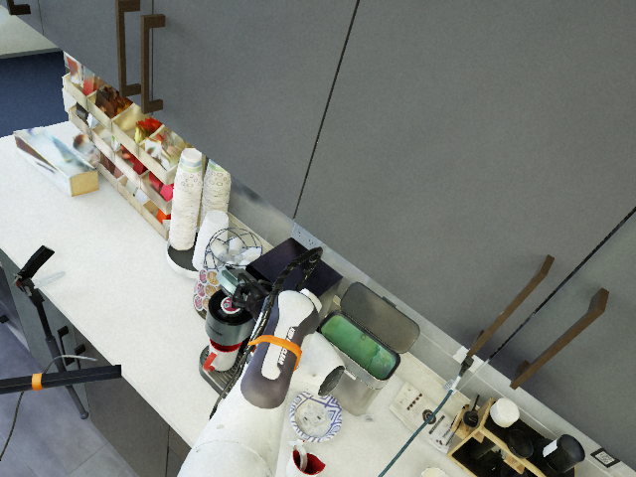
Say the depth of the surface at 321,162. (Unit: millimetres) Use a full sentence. The depth of the surface at 321,162 is 823 millimeters.
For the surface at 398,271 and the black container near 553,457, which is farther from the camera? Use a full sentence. Between the surface at 398,271 and the black container near 553,457, the object deeper in the scene is the black container near 553,457.
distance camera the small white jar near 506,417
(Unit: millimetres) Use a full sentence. Seen from the camera, the small white jar near 506,417 lies at a depth of 1150 millimeters.
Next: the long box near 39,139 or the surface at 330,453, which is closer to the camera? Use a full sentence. Measured from the camera, the closer of the long box near 39,139 and the surface at 330,453 is the surface at 330,453.
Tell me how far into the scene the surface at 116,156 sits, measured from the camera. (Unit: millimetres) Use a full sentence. The surface at 116,156 sits 1597 millimeters from the camera.
